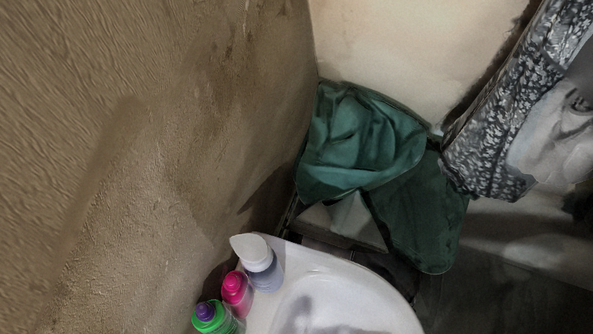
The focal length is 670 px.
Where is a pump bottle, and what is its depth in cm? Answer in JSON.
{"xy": [262, 262], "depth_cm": 103.8}
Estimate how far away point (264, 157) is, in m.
1.165
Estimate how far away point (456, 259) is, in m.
2.028
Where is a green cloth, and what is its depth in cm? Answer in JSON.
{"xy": [356, 136], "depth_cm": 128.8}
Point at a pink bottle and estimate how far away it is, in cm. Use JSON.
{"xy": [238, 301], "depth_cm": 105.0}
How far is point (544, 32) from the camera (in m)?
0.809
